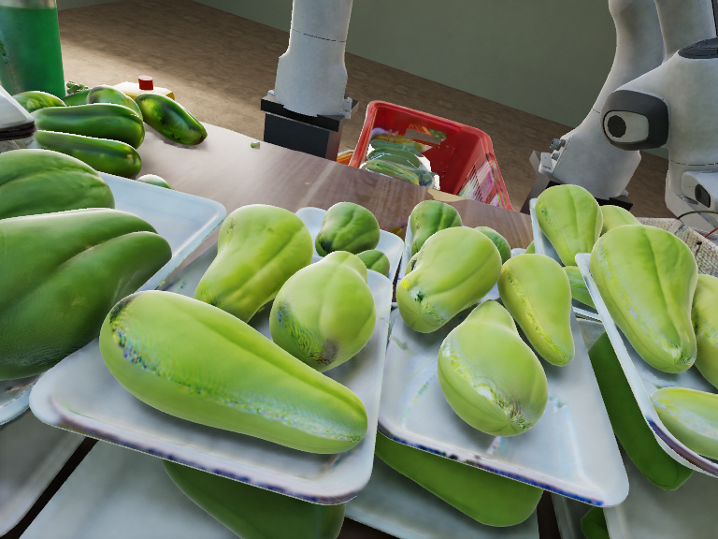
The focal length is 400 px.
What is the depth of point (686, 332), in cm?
22.9
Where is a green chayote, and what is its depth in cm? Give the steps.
Pixel: (489, 342)
Edge pixels: (458, 325), (525, 432)
Size in pixels = sqrt((525 - 458)^2 + (432 - 325)^2) = 126 px
Actual size ≈ 6.6 cm
Depth = focal length * actual size / size in pixels = 400 * 6.6 / 126 = 21.0 cm
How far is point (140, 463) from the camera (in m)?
0.240
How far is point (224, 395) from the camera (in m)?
0.160
